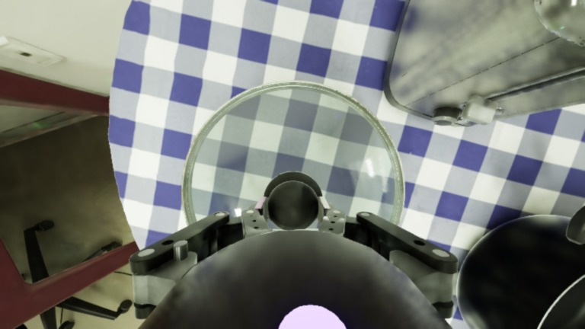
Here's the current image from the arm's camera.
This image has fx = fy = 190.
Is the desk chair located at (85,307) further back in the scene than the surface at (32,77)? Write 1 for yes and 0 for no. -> 1
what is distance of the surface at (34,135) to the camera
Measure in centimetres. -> Maybe 101 cm.
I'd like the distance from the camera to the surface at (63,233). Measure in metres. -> The camera is 1.09 m from the surface at (63,233).
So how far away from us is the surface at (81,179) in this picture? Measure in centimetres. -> Close to 105 cm.
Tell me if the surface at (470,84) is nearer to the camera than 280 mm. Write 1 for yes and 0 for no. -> 1
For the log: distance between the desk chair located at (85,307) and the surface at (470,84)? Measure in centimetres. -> About 174 cm apart.
